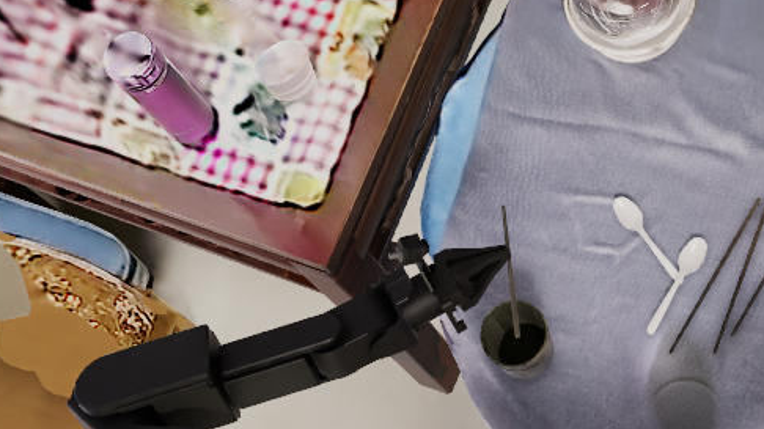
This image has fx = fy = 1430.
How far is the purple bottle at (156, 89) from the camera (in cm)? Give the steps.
Actual span ≈ 6.6 cm
Opposite edges: (140, 106), (177, 69)
Span in the image = √((177 - 140)² + (106 - 69)²) = 52 px
Depth = focal length × actual span / span in the image = 1430 × 6.6 / 52 = 181.5 cm
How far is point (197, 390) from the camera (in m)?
1.651
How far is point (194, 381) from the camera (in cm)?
164.5
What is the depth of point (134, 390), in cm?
165.1
